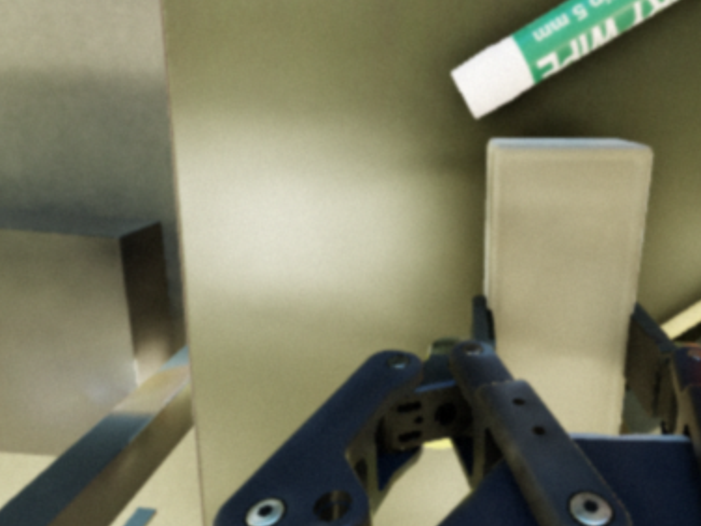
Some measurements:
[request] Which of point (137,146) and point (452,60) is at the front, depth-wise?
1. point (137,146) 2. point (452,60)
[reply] 2
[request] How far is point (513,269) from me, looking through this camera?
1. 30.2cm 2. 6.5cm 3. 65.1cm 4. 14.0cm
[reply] 4
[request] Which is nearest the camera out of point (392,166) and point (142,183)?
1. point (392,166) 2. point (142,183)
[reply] 1
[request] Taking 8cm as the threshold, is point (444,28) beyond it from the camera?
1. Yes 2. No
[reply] 1
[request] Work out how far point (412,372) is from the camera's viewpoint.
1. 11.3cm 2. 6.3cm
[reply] 1
